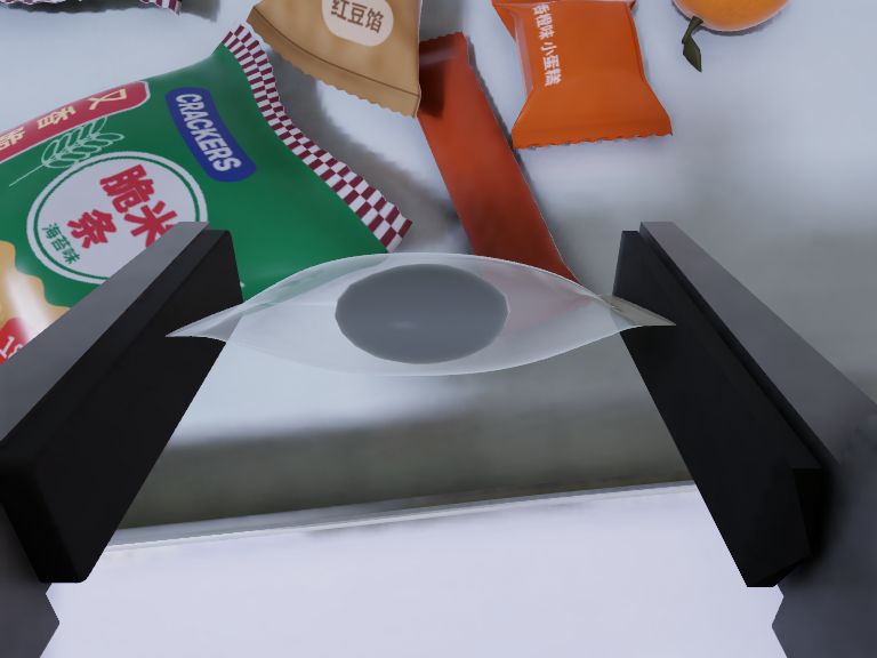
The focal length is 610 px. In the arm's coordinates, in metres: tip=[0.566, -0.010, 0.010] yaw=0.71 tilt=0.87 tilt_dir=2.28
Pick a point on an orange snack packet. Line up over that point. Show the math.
Orange snack packet: at (563, 81)
Spot straight below the gripper: (431, 421)
Error right in the picture ≈ 0.042 m
Error up in the picture ≈ 0.107 m
Picture right, in the arm's axes = (cos(yaw), sin(yaw)) = (cos(0.71), sin(0.71)) = (0.758, 0.652)
Picture up, in the arm's axes = (-sin(yaw), cos(yaw)) = (-0.652, 0.758)
Move = error right · picture right + error up · picture up = 0.042 · (0.758, 0.652) + 0.107 · (-0.652, 0.758) = (-0.038, 0.108) m
Goal = tip + move = (0.566, -0.010) + (-0.038, 0.108) = (0.528, 0.098) m
Distance to move = √((-0.038)² + 0.108²) = 0.114 m
Already lined up (within 0.02 m)? 0.114 ≥ 0.02, so no
